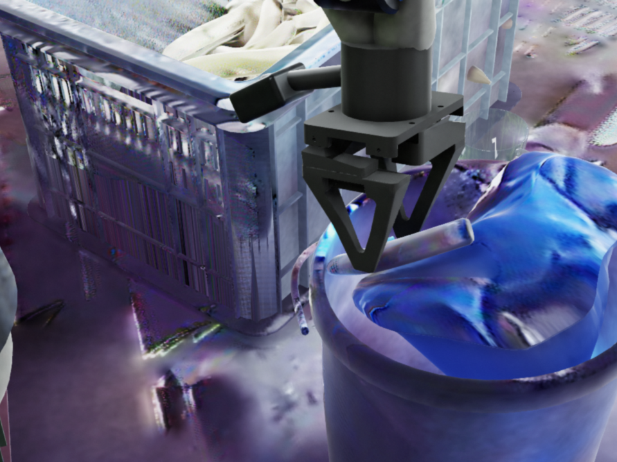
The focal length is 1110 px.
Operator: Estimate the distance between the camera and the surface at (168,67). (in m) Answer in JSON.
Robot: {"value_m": 0.934}
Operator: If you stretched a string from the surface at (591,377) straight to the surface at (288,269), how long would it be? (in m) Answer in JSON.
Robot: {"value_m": 0.433}
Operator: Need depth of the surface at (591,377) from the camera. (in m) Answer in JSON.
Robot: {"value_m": 0.702}
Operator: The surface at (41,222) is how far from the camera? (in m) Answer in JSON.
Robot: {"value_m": 1.212}
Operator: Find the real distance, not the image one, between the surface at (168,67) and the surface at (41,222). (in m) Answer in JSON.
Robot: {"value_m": 0.353}
